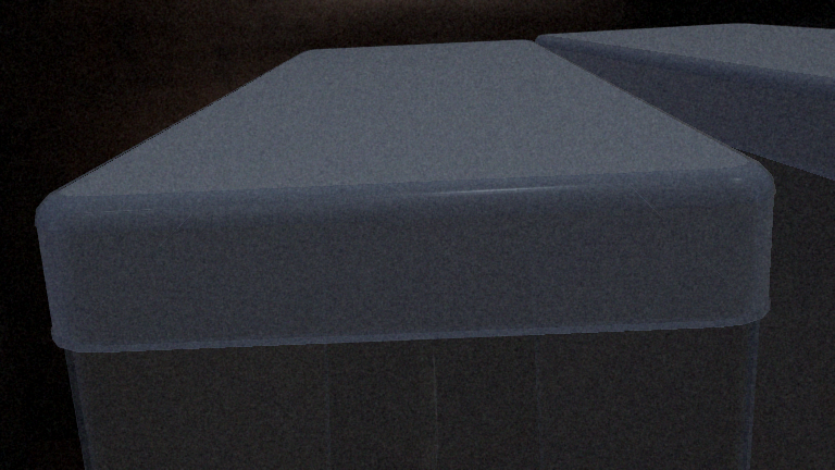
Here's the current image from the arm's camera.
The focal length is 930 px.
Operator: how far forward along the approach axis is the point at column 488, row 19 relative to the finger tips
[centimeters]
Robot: about 28.5cm
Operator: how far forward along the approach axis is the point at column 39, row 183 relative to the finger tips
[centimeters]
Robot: about 23.5cm
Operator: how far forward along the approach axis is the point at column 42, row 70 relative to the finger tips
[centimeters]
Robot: about 24.8cm
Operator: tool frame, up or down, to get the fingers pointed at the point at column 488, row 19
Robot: down
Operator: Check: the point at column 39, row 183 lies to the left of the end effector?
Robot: yep
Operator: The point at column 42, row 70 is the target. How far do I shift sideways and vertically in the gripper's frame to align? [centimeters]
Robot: 14.0cm to the left / 4.7cm down
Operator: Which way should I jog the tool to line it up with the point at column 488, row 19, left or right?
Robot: right
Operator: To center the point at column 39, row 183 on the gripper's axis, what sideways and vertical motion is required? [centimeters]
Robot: 14.5cm to the left / 8.7cm down
